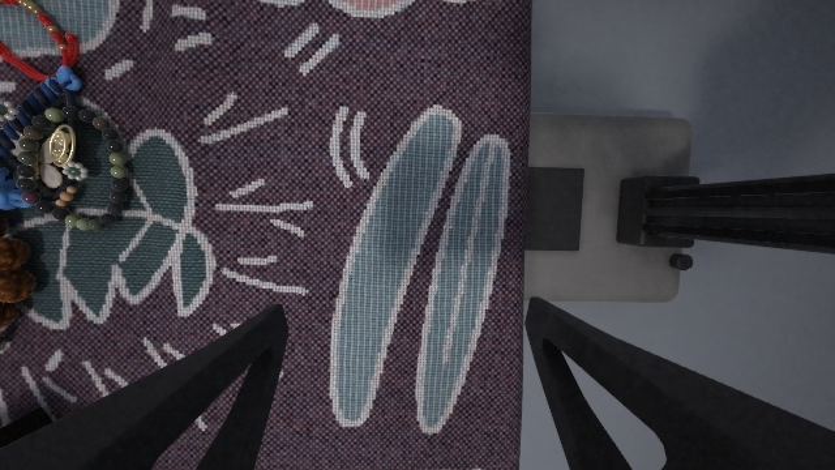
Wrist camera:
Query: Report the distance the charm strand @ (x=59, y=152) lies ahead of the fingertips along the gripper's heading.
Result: 4 inches
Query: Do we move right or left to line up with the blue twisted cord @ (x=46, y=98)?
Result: Left
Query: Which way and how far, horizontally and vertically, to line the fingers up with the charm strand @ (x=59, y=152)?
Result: 8 inches to the left / 1 inch up
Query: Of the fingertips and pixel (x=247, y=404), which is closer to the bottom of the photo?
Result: Pixel (x=247, y=404)
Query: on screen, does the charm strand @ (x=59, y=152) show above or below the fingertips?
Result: Above
